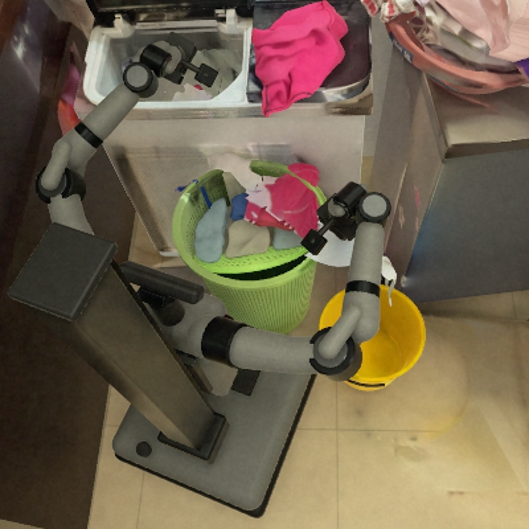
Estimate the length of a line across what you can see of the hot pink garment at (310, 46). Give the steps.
True span ≈ 25.9 cm
Opposite edges: (256, 75), (347, 28)
Span in the image = √((347 − 256)² + (75 − 28)²) = 102 px
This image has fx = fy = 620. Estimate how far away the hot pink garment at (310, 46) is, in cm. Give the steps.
Distance from the camera = focal length × true span ÷ span in the image = 620 × 25.9 ÷ 102 = 157.4 cm
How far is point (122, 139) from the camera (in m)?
1.697
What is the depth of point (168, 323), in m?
1.296
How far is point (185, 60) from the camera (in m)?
1.446
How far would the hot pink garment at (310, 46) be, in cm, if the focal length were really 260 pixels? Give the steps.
Distance from the camera = focal length × true span ÷ span in the image = 260 × 25.9 ÷ 102 = 66.0 cm
